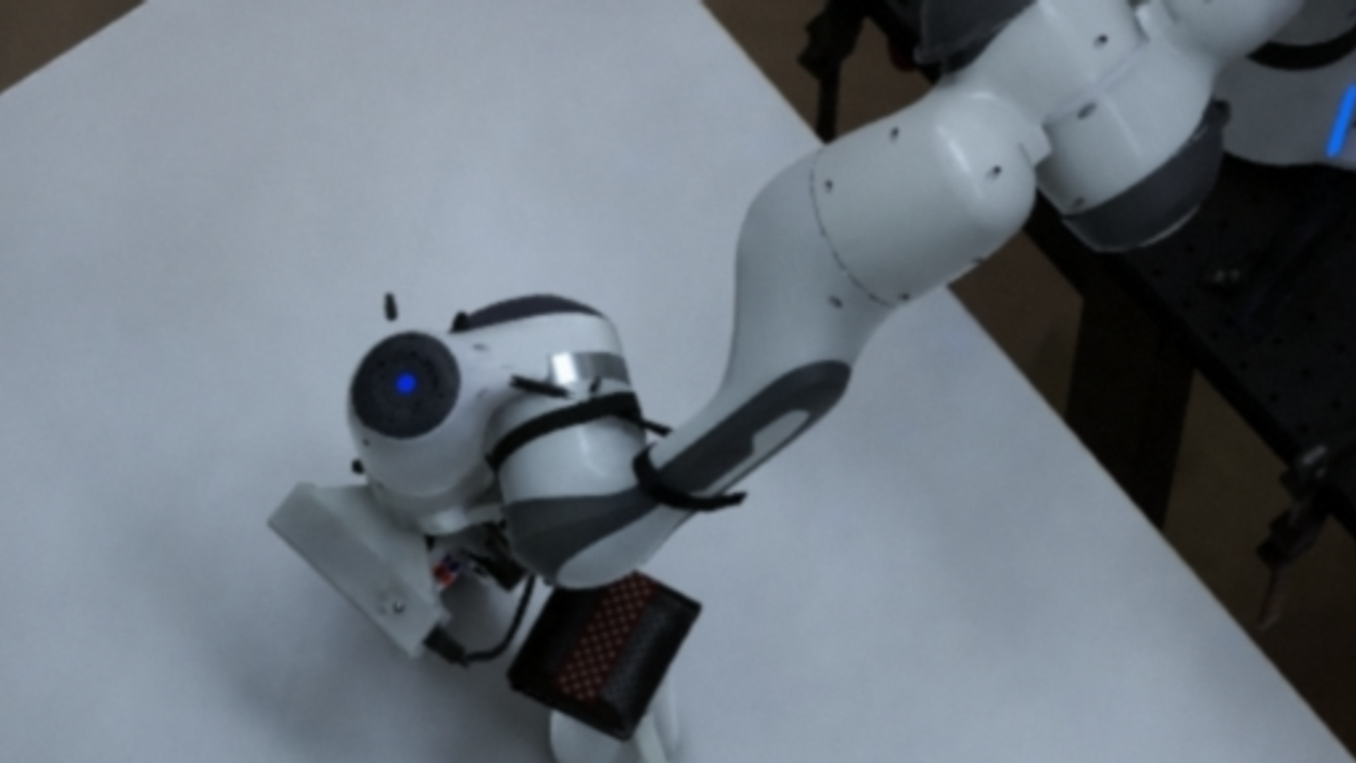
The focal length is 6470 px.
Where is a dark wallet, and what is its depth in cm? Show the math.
Location: (586, 674)
Endpoints: (540, 609), (664, 678)
Span in the image = √((664 - 540)² + (678 - 609)²) = 142 px
Real span ≈ 9.3 cm
Depth = focal length × real span / span in the image = 6470 × 9.3 / 142 = 423.7 cm
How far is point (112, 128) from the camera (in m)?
4.499
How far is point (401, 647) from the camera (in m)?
4.153
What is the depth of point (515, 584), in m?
4.247
